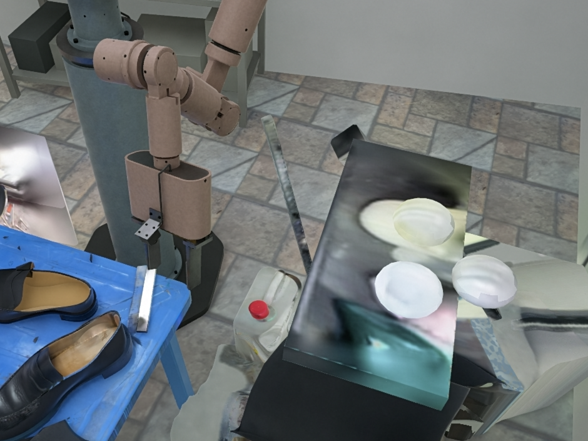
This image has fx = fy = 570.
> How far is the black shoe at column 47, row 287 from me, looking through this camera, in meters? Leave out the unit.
1.11
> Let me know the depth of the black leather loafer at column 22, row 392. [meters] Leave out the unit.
0.93
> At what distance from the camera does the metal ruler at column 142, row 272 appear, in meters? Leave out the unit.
1.18
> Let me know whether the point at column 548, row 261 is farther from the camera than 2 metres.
no
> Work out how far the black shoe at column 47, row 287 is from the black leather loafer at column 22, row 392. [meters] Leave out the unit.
0.24
